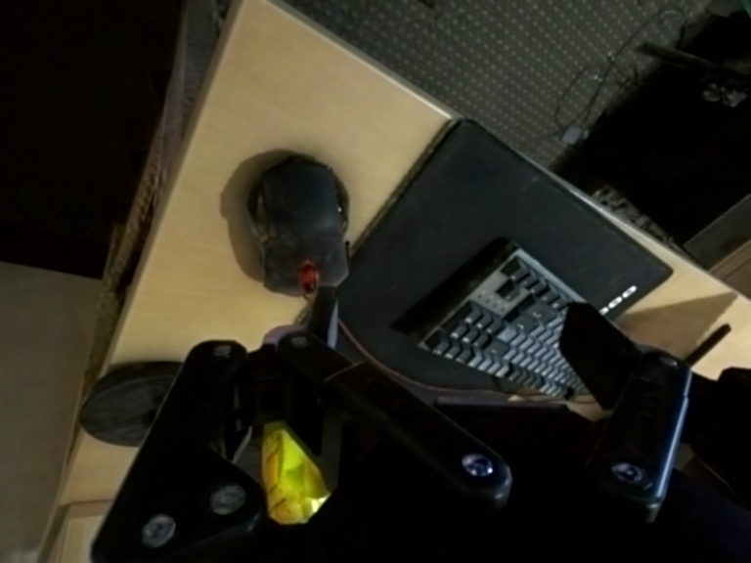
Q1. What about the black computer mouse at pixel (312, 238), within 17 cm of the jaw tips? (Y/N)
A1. Y

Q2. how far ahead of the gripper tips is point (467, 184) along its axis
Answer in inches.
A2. around 6.6 in

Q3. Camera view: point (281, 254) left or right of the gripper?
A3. left

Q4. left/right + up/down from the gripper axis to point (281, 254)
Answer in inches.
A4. left: 3.5 in / down: 0.7 in

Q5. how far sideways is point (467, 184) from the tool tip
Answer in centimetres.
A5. right: 4.3 cm

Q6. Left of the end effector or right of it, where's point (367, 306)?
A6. left

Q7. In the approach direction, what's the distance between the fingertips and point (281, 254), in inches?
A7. around 4.3 in

